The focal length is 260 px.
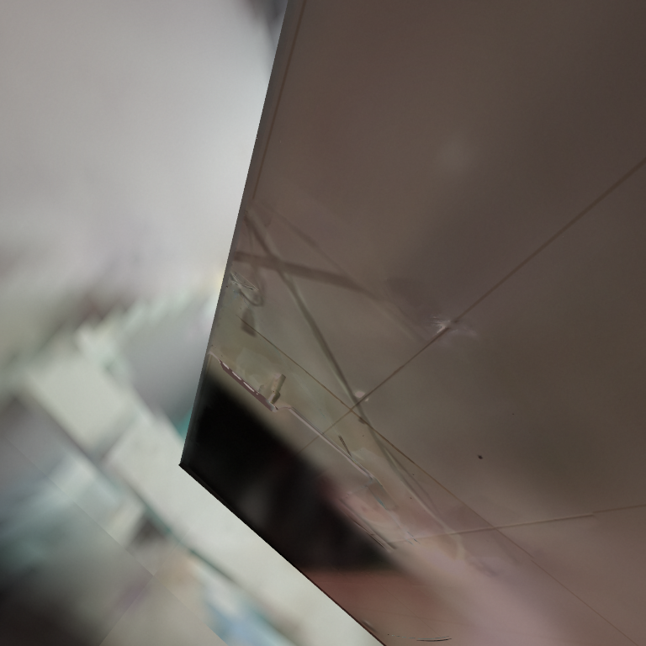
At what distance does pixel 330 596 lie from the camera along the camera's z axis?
114.2cm

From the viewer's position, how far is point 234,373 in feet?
2.03

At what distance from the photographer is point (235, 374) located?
0.62m

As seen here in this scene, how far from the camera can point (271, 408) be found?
613mm

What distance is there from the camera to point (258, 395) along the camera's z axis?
0.61 metres

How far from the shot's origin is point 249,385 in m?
0.61

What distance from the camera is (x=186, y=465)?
4.002ft

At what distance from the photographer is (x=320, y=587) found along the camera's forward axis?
45.16 inches

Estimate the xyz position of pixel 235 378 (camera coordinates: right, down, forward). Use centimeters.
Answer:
(-20.6, 13.0, 62.4)

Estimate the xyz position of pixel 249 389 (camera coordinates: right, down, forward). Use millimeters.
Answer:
(-172, 154, 618)

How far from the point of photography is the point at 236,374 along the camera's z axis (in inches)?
24.21

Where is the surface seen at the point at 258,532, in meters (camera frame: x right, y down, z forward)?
(-0.286, 0.934, 1.176)
